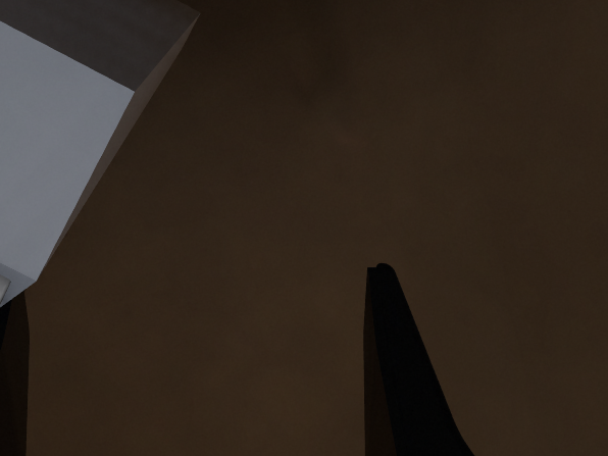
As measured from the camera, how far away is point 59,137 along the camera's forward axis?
0.298ft

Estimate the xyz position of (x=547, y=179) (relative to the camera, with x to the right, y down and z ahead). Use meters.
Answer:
(0.129, -0.026, 0.732)

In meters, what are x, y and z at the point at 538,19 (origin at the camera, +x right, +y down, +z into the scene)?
(0.122, -0.109, 0.717)

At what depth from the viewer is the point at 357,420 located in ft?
2.452

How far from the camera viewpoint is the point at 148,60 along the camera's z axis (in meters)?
0.125

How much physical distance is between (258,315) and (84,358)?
0.315ft

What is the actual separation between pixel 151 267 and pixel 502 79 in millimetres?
210

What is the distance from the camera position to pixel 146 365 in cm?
73.5

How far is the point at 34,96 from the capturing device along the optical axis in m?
0.090

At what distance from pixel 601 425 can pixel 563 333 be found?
57mm

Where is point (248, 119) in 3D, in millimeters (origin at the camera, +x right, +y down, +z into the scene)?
(-29, -57, 716)

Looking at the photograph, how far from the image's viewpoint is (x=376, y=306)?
0.513ft

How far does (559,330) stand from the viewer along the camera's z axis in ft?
2.448

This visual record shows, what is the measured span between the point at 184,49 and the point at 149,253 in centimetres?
10.9

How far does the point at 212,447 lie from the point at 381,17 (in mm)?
247

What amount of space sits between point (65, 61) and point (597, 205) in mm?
668

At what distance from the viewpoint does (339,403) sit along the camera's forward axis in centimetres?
74.5

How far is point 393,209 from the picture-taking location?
72.9 cm
